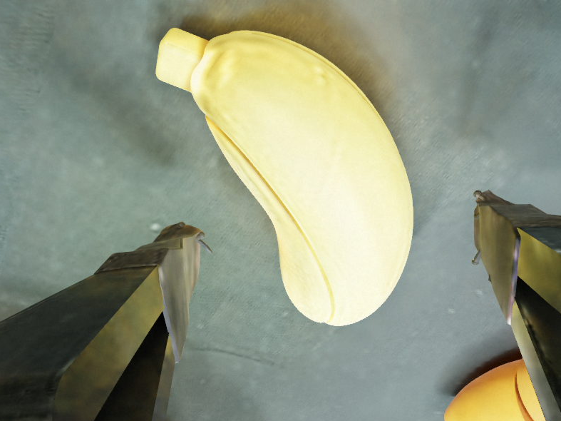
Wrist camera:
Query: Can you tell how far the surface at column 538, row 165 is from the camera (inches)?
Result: Roughly 6 in.
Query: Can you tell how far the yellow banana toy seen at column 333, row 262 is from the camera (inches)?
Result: Roughly 5 in.
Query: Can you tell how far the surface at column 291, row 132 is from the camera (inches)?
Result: Roughly 5 in.
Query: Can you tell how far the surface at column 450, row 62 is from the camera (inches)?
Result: Roughly 6 in.
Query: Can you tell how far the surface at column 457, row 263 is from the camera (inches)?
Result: Roughly 7 in.
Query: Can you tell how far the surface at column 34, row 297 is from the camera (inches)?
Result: Roughly 8 in.
